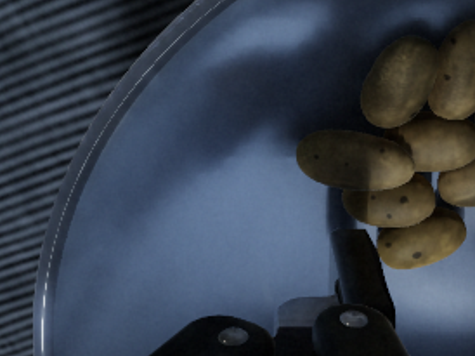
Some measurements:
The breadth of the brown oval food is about 12 millimeters.
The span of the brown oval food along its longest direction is 20 millimeters.
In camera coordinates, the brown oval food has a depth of 152 millimeters.
